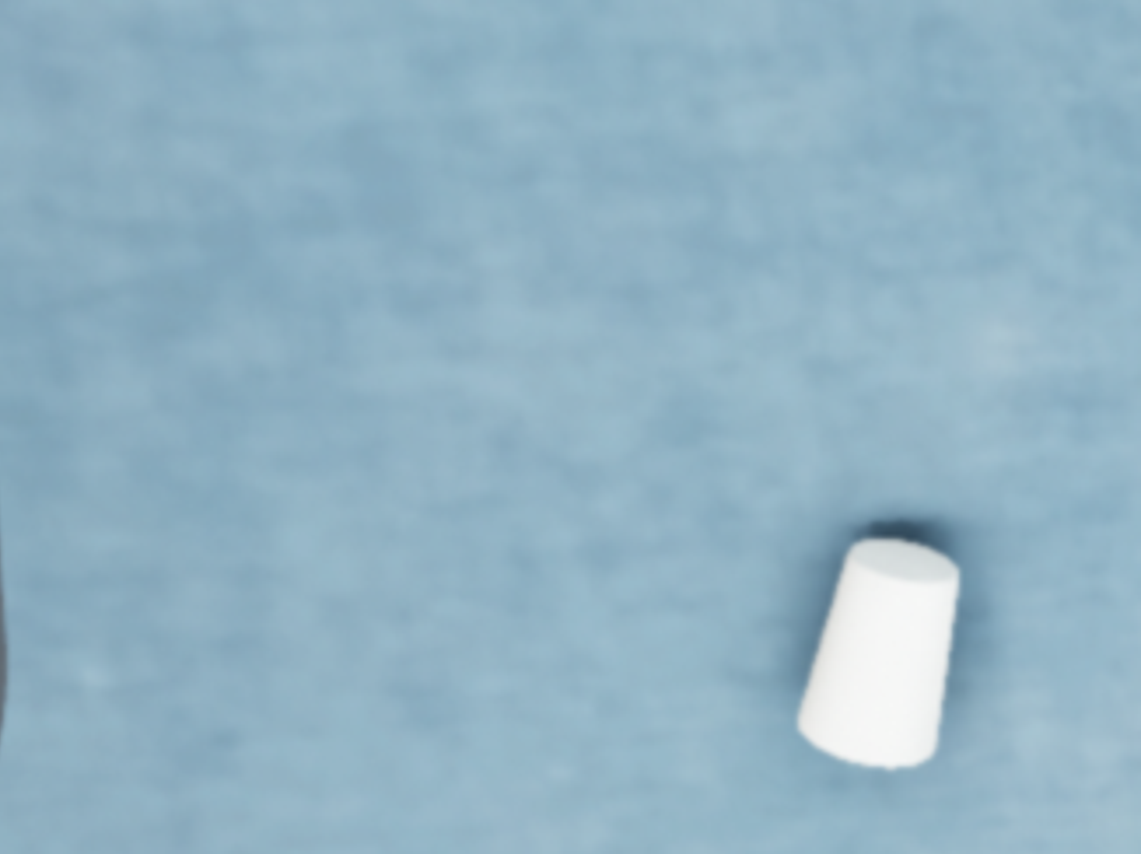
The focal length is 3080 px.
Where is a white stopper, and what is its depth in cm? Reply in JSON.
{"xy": [901, 628], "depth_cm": 42.2}
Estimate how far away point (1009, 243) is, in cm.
42.0
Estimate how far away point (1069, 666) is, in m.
0.44
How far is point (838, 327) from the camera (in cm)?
42.4
